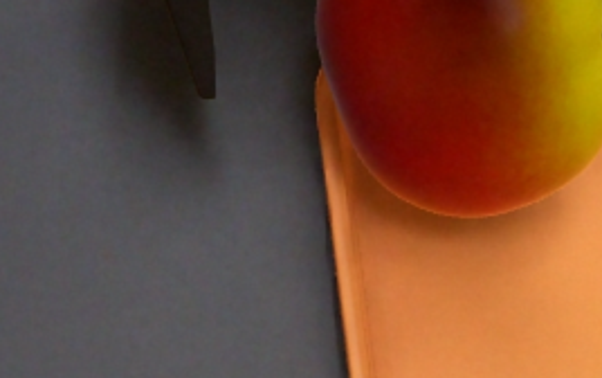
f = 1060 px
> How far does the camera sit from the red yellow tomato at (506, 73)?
0.199 m
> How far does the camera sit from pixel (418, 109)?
0.205 m
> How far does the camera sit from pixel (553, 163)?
0.211 m
